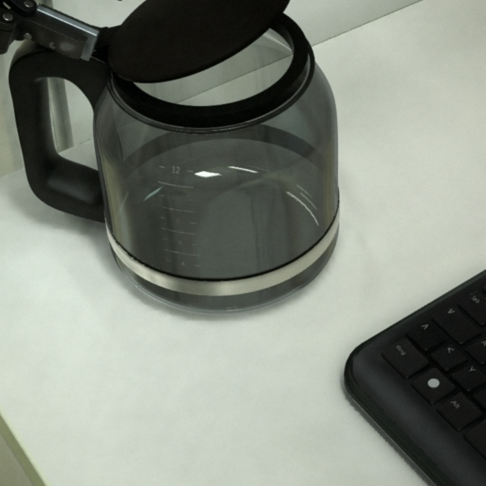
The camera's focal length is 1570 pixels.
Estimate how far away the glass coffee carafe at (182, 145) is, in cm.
94.8
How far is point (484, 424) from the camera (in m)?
0.862
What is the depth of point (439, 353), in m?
0.903
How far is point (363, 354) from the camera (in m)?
0.915
